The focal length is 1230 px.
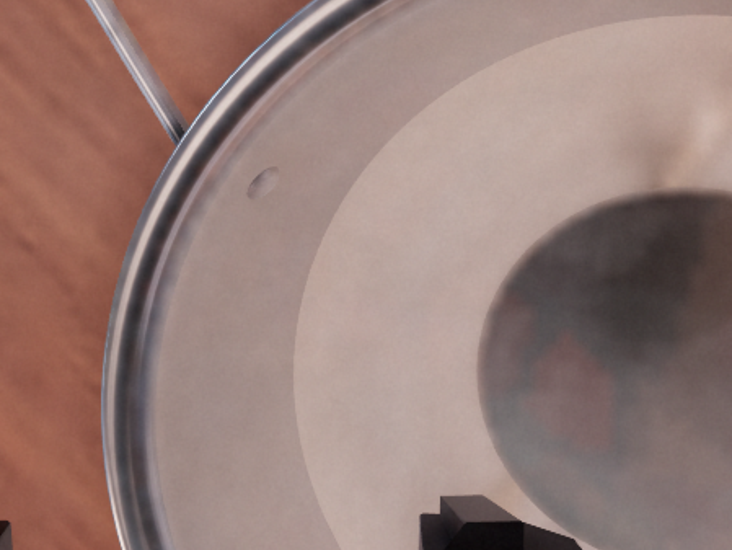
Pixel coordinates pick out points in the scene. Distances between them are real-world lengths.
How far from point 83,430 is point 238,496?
34mm

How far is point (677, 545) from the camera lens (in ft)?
0.420

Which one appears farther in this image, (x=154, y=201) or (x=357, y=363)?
(x=357, y=363)

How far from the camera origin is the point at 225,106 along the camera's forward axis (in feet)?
0.315

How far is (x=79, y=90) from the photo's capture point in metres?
0.133

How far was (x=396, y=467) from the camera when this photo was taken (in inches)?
5.16

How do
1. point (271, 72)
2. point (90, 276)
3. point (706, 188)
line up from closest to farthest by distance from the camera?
point (271, 72)
point (706, 188)
point (90, 276)

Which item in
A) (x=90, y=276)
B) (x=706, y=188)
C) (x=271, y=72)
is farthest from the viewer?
(x=90, y=276)

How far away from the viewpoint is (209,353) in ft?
0.379

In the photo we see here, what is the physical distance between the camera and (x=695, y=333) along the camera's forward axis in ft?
0.395

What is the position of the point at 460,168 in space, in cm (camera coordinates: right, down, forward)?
(0.9, -1.0, 11.8)

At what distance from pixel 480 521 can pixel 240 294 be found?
0.132 ft

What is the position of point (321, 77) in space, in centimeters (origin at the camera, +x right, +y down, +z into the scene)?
(-0.3, -1.5, 9.6)

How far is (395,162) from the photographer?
0.379 ft

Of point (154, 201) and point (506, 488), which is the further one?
point (506, 488)

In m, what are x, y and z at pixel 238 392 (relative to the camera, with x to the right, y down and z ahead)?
(-0.012, 0.012, 0.121)

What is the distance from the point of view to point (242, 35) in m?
0.125

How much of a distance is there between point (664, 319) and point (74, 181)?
0.215 feet

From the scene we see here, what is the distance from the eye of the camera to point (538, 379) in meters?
0.127

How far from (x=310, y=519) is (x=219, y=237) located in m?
0.036

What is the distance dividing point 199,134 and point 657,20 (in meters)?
0.039
